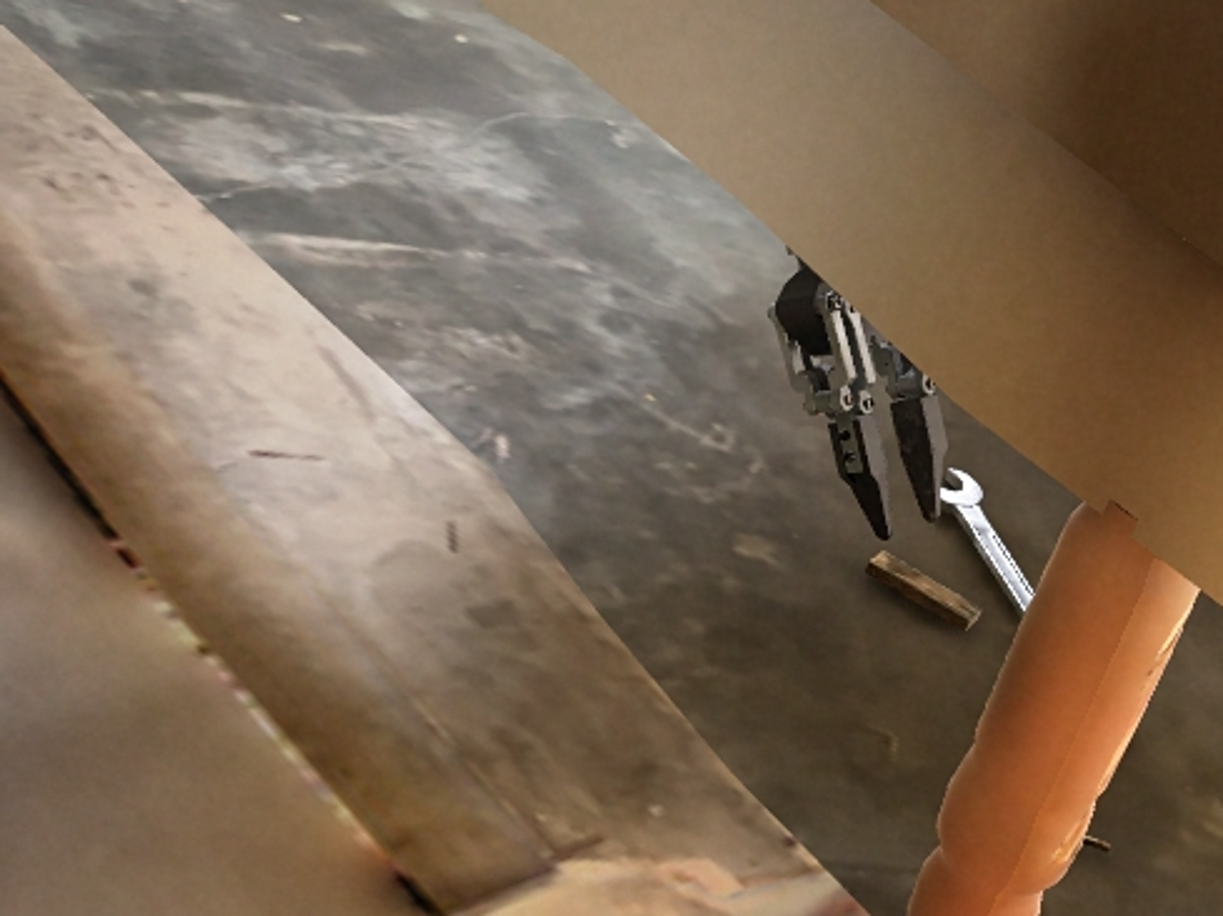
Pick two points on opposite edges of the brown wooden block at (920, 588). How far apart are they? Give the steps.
True size ~ 5.8 cm
Endpoints: (872, 560), (974, 621)
Size in the image = sqrt((974 - 872)**2 + (621 - 560)**2) = 119 px
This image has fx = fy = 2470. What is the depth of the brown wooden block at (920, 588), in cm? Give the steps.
Depth = focal length * true size / size in the image = 2470 * 5.8 / 119 = 120.4 cm
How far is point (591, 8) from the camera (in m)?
1.006
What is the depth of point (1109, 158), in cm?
83.1
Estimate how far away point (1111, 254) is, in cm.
85.7
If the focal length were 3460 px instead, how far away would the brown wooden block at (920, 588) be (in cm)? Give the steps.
Depth = focal length * true size / size in the image = 3460 * 5.8 / 119 = 168.6 cm
